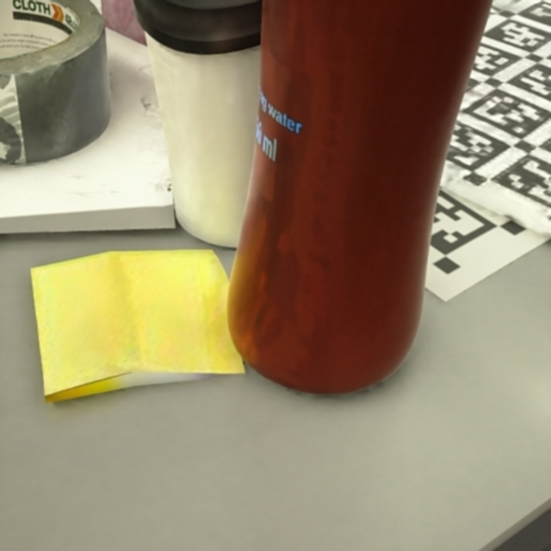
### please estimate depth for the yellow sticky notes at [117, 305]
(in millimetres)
Depth: 353 mm.

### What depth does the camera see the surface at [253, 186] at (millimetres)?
Looks like 300 mm.

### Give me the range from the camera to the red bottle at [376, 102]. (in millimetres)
Depth: 250 mm.

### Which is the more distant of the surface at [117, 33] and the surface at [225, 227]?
Farther: the surface at [117, 33]

